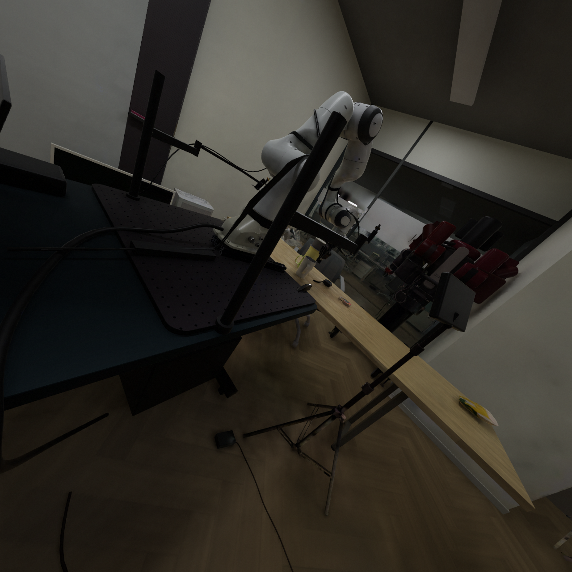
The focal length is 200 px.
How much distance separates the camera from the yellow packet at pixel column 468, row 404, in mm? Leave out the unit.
961
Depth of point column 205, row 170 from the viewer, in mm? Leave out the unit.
2061
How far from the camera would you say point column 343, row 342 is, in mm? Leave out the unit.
2349
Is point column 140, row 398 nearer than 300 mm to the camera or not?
no
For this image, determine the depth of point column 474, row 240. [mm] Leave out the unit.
1797
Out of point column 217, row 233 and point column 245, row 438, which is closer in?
point column 217, row 233
